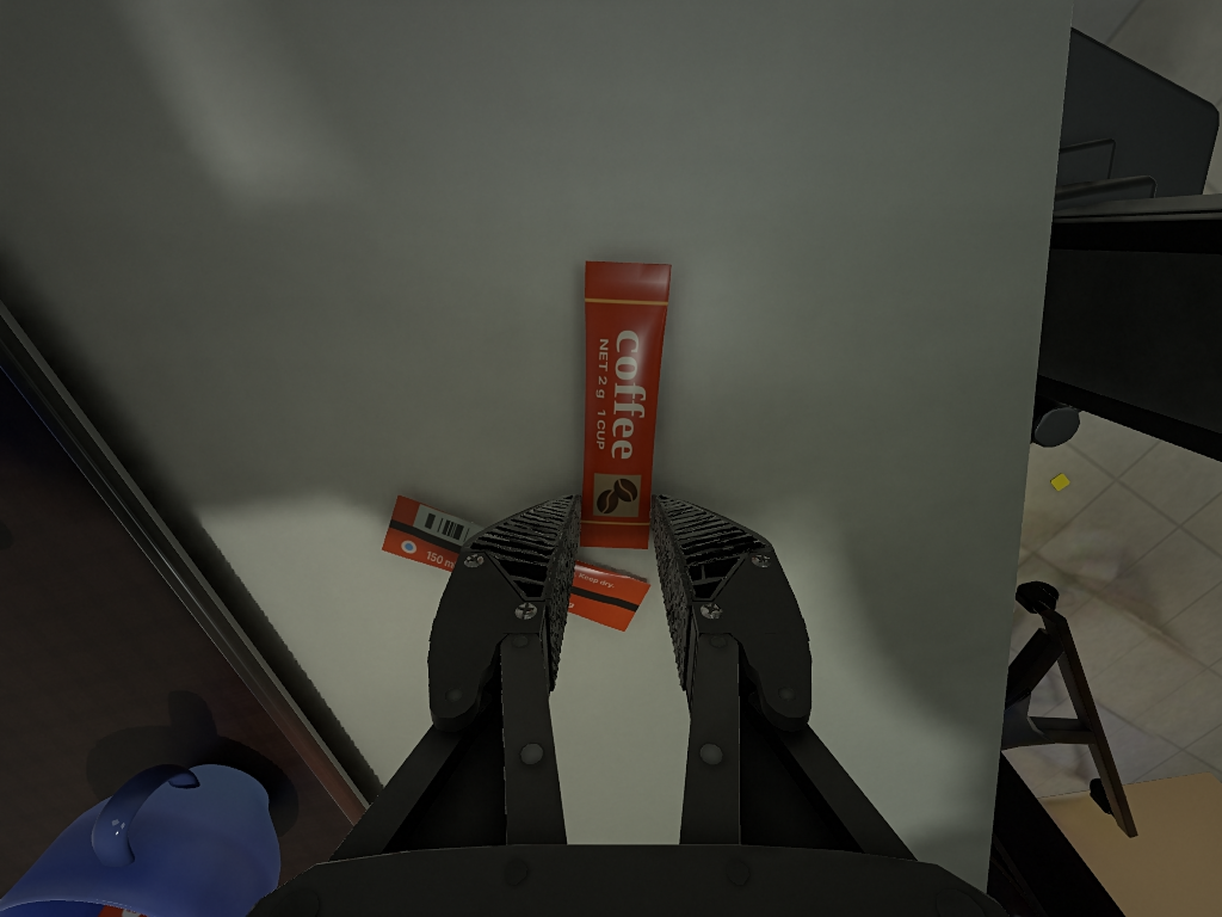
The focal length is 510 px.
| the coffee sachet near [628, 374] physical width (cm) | 2.3 |
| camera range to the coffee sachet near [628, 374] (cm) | 16.0 |
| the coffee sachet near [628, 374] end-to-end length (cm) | 9.7 |
